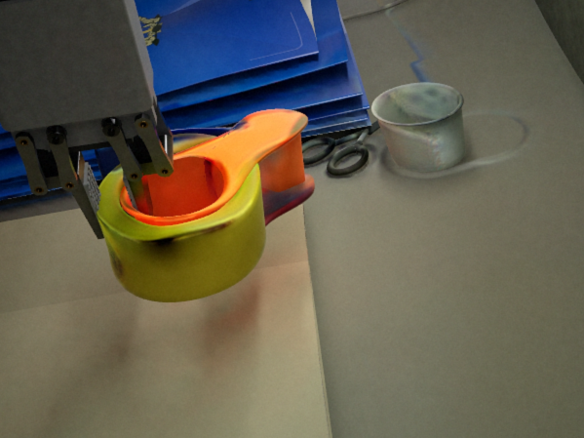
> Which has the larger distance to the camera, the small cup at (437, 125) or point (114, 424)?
The small cup at (437, 125).
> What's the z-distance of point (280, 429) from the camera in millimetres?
679 millimeters.
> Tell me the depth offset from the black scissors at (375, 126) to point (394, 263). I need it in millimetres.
-173 millimeters.
